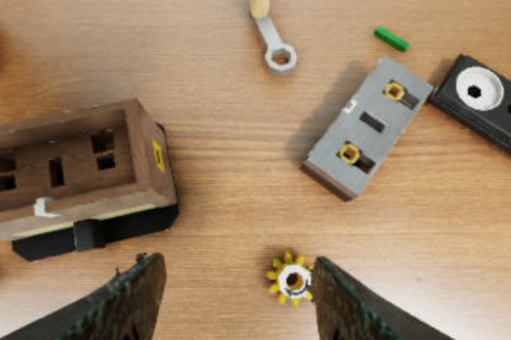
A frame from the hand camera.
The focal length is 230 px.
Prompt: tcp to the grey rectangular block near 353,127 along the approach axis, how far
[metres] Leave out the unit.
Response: 0.12

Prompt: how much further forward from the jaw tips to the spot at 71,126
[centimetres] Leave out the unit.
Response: 9

